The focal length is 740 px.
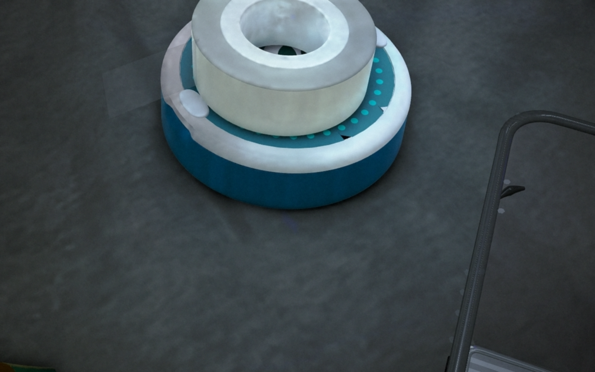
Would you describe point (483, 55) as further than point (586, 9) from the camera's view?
No

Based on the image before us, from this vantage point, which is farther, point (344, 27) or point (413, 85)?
point (413, 85)

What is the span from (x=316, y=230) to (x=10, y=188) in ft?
0.299

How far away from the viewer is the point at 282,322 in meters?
0.198

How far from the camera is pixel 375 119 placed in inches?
8.63

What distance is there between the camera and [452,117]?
9.98 inches

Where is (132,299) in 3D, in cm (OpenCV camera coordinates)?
(-4.4, 3.0, 19.8)

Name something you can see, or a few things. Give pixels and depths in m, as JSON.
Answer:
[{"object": "white tape roll", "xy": [247, 93], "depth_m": 0.200}]

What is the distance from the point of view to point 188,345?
0.191 meters

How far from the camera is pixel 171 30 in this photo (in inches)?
10.61

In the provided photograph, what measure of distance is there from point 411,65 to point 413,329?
0.351 feet

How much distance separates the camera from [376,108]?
0.222 m

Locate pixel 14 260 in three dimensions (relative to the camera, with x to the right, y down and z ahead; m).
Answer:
(-0.078, 0.020, 0.204)

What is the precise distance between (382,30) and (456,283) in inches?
4.37

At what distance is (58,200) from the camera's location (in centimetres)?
21.9

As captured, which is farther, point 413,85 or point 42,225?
point 413,85

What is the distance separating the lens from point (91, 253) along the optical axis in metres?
0.207
